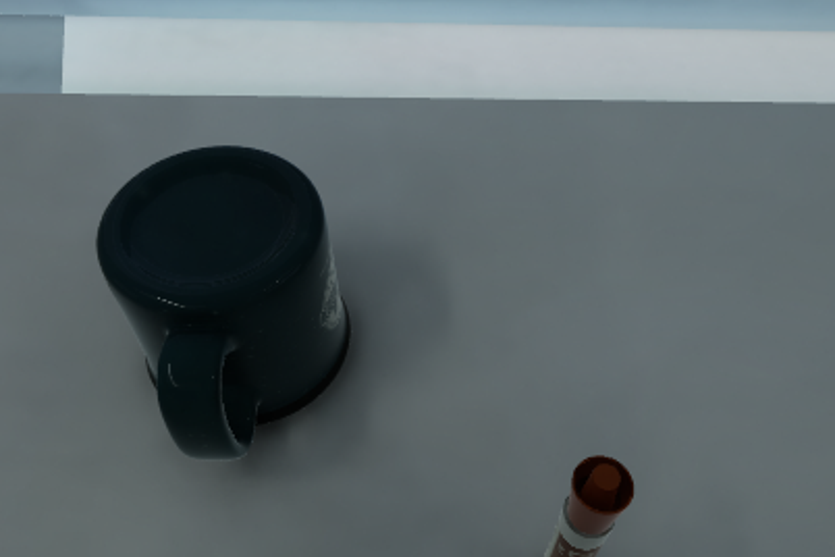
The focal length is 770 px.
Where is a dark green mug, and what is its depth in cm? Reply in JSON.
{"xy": [256, 314], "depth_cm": 30.8}
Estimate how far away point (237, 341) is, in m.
0.315
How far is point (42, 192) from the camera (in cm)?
45.9
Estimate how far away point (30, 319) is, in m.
0.405
